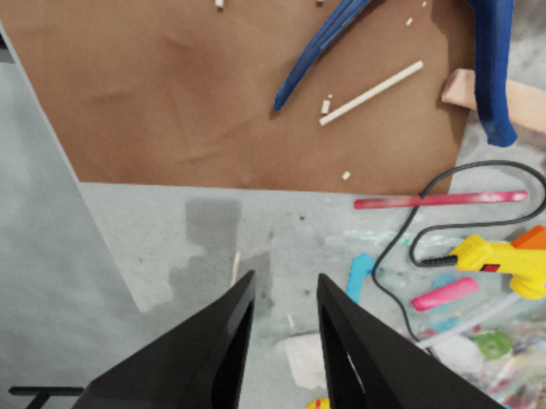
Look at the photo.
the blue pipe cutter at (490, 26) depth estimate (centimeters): 13
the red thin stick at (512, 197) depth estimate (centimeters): 18
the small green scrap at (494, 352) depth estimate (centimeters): 26
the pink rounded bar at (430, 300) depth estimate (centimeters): 23
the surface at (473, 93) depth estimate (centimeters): 15
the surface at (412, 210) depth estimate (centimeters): 20
